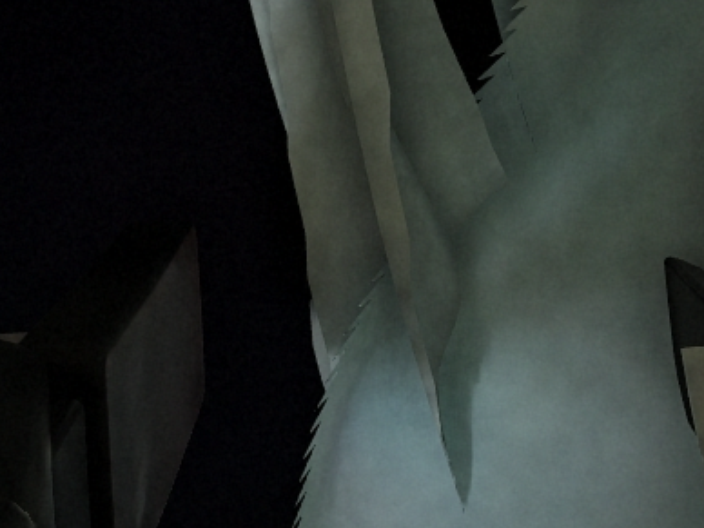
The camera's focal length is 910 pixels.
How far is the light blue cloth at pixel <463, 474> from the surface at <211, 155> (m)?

0.05

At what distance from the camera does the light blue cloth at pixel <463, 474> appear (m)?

0.09

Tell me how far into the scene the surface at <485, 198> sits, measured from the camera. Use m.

0.10

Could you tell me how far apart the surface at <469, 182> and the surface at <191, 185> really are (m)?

0.04

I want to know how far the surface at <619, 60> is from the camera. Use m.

0.09

